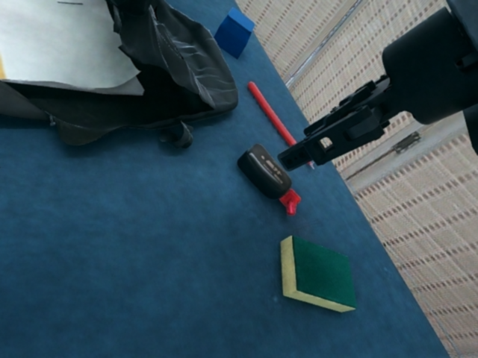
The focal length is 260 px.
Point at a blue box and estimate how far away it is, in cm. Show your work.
Pixel: (233, 34)
Edge pixels: (223, 49), (245, 16)
Size in the image = sqrt((245 - 223)^2 + (49 - 16)^2) = 40 px
Real size ≈ 8.2 cm
Depth = focal length * real size / size in the image = 260 * 8.2 / 40 = 53.3 cm
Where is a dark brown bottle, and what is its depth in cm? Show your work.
Pixel: (267, 172)
Edge pixels: (245, 151), (284, 195)
Size in the image = sqrt((284 - 245)^2 + (195 - 151)^2) = 59 px
Real size ≈ 8.1 cm
Depth = focal length * real size / size in the image = 260 * 8.1 / 59 = 35.7 cm
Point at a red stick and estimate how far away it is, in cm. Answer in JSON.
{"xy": [270, 111], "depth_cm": 49.2}
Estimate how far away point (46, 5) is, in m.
0.337
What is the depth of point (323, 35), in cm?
73.8
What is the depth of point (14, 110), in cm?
24.1
